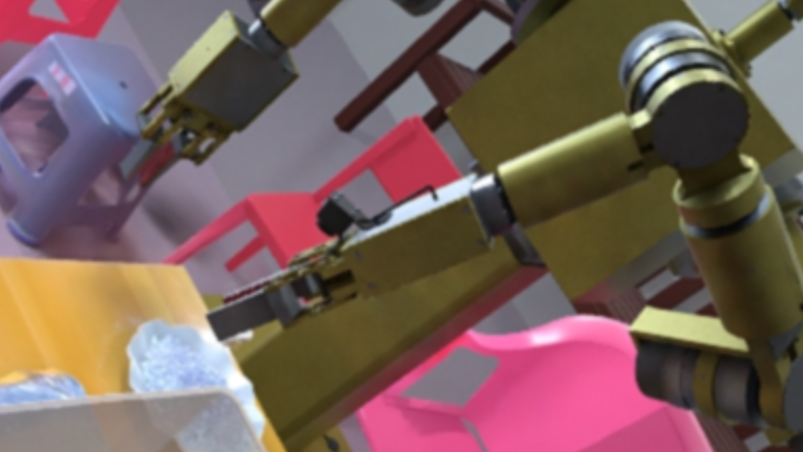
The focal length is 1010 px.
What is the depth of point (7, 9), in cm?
188.8
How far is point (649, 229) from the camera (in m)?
1.149
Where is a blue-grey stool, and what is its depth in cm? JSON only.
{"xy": [105, 128], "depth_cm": 179.1}
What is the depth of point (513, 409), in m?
2.064
